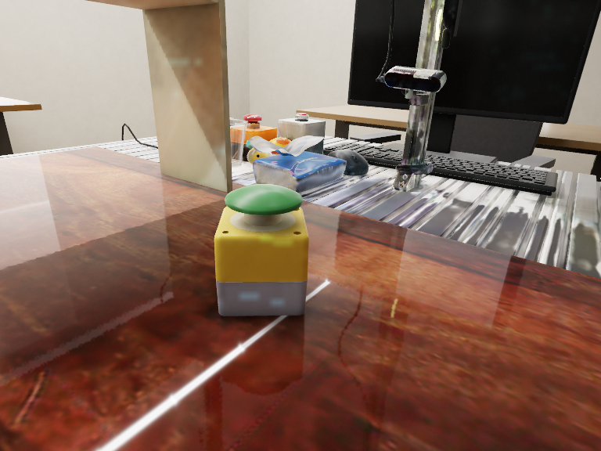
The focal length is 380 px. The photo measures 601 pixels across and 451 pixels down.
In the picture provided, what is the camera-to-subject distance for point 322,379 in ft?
0.776

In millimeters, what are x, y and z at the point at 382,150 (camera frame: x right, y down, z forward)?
(185, -169, 850)

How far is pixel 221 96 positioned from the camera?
52.8cm

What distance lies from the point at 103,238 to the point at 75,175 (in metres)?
0.295

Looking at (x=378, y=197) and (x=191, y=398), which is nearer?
(x=191, y=398)

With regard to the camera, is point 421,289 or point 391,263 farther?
point 391,263

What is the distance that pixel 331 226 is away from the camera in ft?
1.544

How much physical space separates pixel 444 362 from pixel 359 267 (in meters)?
0.136

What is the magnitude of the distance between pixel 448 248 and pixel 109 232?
0.386 meters

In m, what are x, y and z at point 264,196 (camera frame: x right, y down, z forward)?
(-0.026, -0.022, 0.276)

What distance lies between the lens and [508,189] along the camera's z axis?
0.665 meters

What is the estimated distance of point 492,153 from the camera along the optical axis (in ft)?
4.725

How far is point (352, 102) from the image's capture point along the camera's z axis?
0.980 m

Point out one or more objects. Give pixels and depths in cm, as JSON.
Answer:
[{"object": "keyboard", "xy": [524, 182], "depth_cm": 64.3}, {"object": "cream wooden shelf", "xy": [199, 31], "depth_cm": 51.7}, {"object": "blue tissue pack", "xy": [313, 171], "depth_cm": 60.9}, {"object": "push-button box", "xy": [263, 278], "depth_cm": 28.0}]

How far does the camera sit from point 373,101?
94.5cm

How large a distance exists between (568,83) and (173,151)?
29.08 inches

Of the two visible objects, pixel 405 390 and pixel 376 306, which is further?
pixel 376 306

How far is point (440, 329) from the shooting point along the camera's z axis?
288 millimetres
